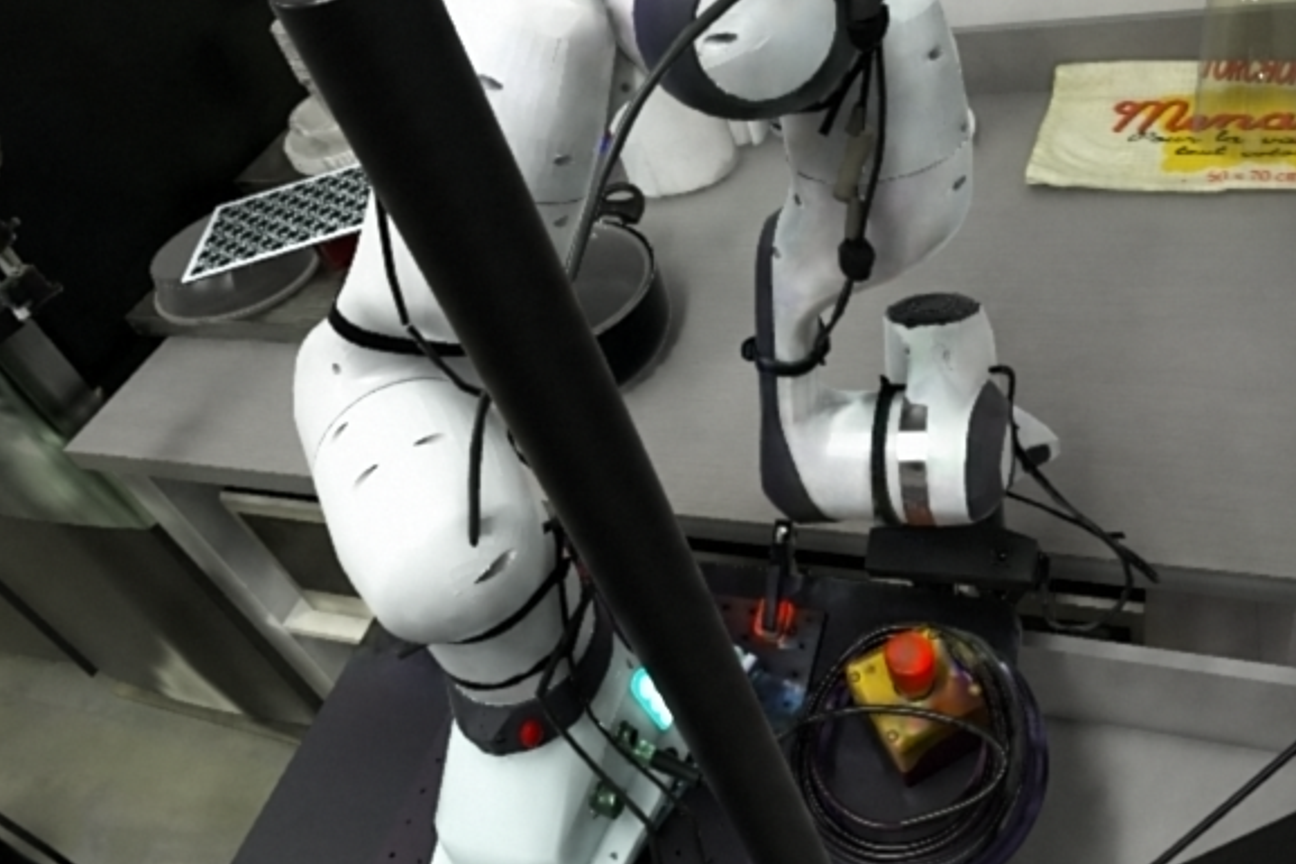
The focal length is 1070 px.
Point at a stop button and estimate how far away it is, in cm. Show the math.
Location: (899, 663)
Edges: (916, 706), (929, 628)
Size in the image = sqrt((929 - 916)^2 + (706 - 628)^2) = 79 px
Physical size: about 6.2 cm
Distance = focal length * physical size / size in the image = 1070 * 6.2 / 79 = 84.0 cm
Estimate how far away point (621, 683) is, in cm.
77.2
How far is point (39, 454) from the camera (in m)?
1.587
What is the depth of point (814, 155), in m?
0.609
